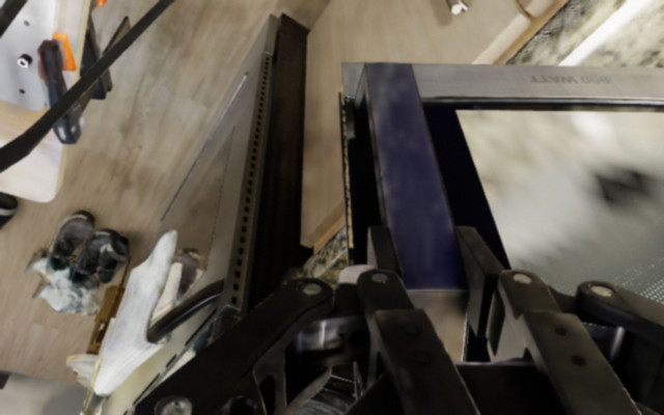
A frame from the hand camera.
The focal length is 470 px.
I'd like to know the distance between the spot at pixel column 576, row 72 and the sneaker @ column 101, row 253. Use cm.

178.2 cm

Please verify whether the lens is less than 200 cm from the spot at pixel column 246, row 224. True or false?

true

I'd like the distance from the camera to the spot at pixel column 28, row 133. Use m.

0.056 m

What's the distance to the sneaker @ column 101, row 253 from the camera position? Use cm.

174.6 cm

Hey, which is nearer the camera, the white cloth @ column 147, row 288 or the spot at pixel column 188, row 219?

the white cloth @ column 147, row 288

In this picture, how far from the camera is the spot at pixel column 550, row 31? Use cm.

34.7 cm

